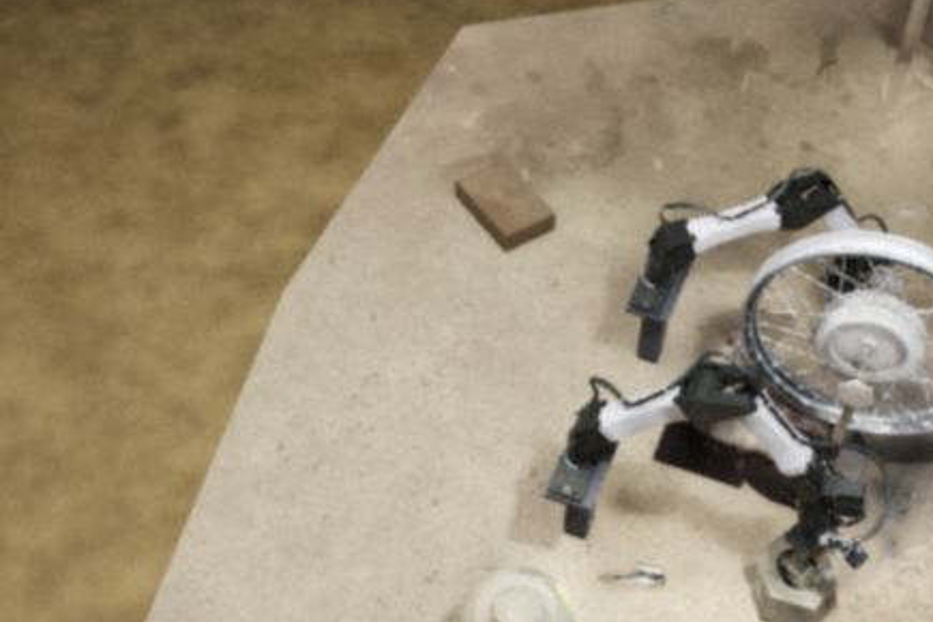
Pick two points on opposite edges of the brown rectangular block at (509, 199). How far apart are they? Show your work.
Real size ≈ 15.9 cm
Edge pixels: (482, 225), (527, 184)
Apparent size = √((527 - 482)² + (225 - 184)²) = 61 px
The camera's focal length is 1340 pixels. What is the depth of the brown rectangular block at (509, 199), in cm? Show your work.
Distance from the camera = focal length × real size / apparent size = 1340 × 15.9 / 61 = 349.3 cm
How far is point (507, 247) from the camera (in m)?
3.30
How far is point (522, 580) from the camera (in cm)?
251.0
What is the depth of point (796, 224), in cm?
283.7
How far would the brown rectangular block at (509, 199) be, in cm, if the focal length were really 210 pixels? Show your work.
Distance from the camera = focal length × real size / apparent size = 210 × 15.9 / 61 = 54.7 cm
